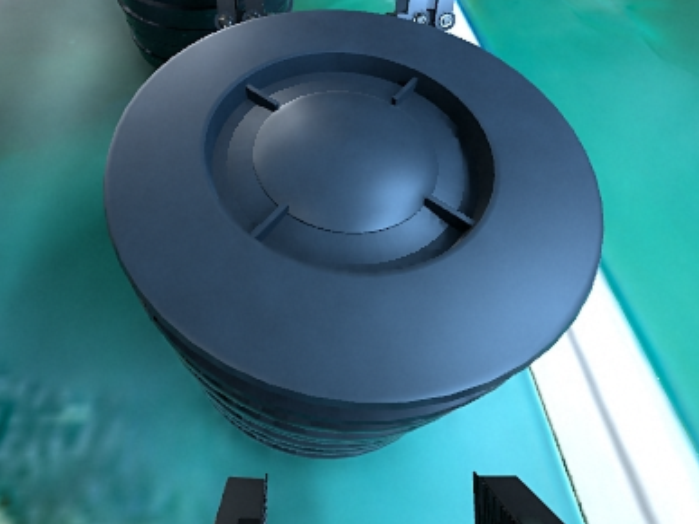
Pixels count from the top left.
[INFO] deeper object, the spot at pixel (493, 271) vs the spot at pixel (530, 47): The spot at pixel (530, 47).
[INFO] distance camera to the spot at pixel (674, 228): 9 inches.
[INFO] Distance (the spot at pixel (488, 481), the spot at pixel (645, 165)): 9 inches.
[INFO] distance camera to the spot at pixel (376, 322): 3 inches.
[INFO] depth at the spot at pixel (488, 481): 4 inches.
